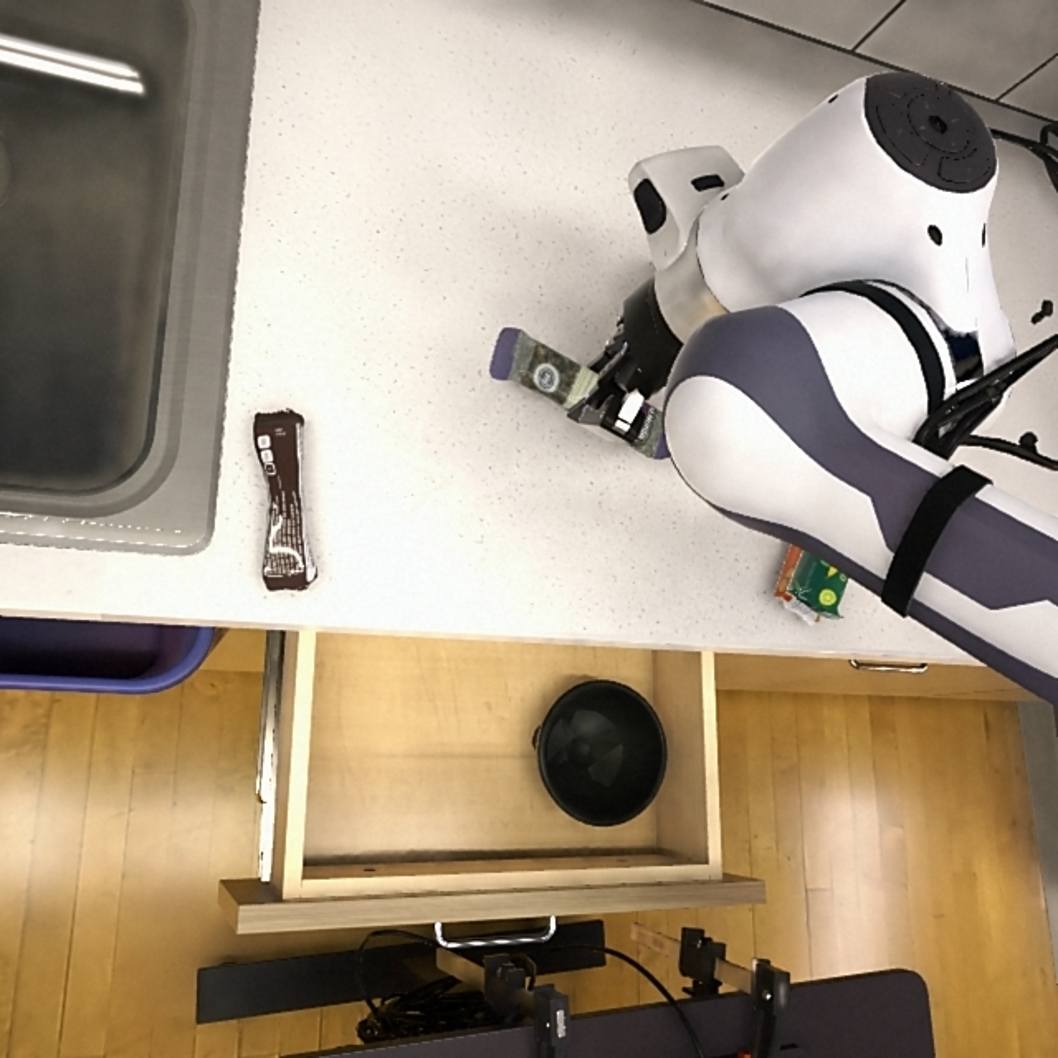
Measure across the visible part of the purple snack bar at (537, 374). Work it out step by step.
True span ≈ 3.6 cm
Edge pixels: (529, 389), (552, 348)
Apparent span = √((552 - 529)² + (389 - 348)²) = 47 px
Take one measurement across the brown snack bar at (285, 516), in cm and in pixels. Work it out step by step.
True span ≈ 12.7 cm
Edge pixels: (279, 410), (290, 589)
Apparent span = √((290 - 279)² + (589 - 410)²) = 179 px
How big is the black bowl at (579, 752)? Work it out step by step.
True span ≈ 12.3 cm
Edge pixels: (553, 704), (651, 801)
Apparent span = √((651 - 553)² + (801 - 704)²) = 138 px
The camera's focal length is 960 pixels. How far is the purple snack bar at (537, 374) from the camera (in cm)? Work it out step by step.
Distance = focal length · true span / apparent span = 960 · 3.6 / 47 = 73.5 cm
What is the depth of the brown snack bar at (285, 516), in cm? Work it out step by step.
Distance = focal length · true span / apparent span = 960 · 12.7 / 179 = 68.1 cm
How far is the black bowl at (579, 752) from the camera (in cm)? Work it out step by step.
Distance = focal length · true span / apparent span = 960 · 12.3 / 138 = 85.6 cm
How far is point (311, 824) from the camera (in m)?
0.785
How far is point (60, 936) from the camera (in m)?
1.295
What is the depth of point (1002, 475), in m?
0.957
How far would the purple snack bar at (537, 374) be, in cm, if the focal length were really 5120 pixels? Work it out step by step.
Distance = focal length · true span / apparent span = 5120 · 3.6 / 47 = 392.2 cm
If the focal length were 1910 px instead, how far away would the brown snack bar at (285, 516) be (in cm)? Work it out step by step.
Distance = focal length · true span / apparent span = 1910 · 12.7 / 179 = 135.5 cm
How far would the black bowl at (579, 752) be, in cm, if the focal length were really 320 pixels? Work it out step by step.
Distance = focal length · true span / apparent span = 320 · 12.3 / 138 = 28.5 cm
